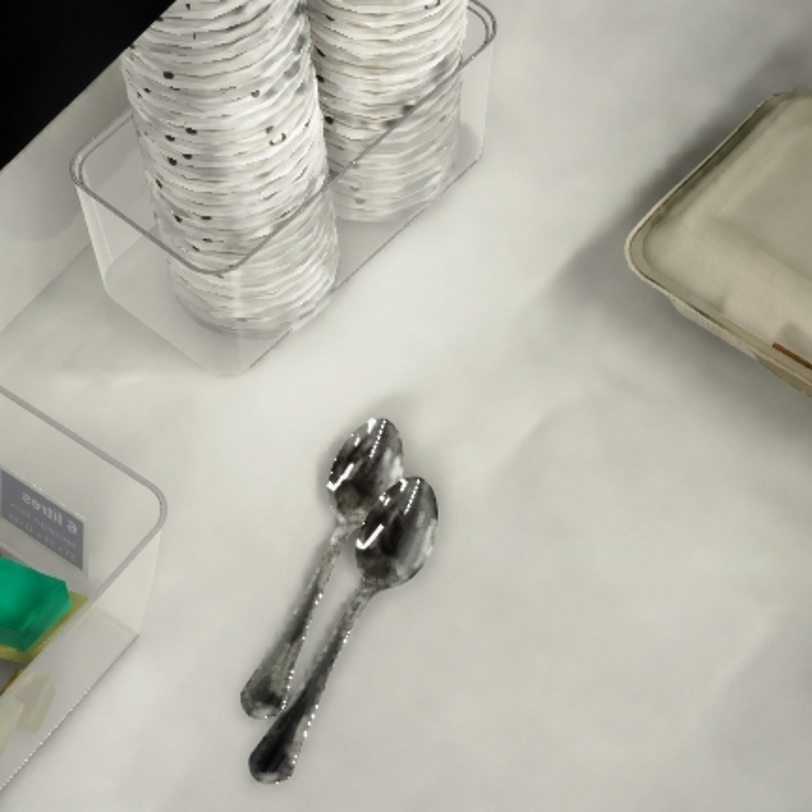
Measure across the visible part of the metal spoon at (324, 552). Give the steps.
Physical size ≈ 16.3 cm
Edge pixels: (244, 710), (391, 423)
Size in the image = √((391 − 244)² + (710 − 423)²) = 322 px
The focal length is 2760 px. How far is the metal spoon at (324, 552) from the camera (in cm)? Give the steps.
Depth = focal length × physical size ÷ size in the image = 2760 × 16.3 ÷ 322 = 139.7 cm
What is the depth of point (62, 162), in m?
1.378
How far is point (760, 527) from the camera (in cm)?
133.1
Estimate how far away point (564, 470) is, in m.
1.354
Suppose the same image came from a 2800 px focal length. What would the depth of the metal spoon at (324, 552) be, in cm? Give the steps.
Depth = focal length × physical size ÷ size in the image = 2800 × 16.3 ÷ 322 = 141.7 cm
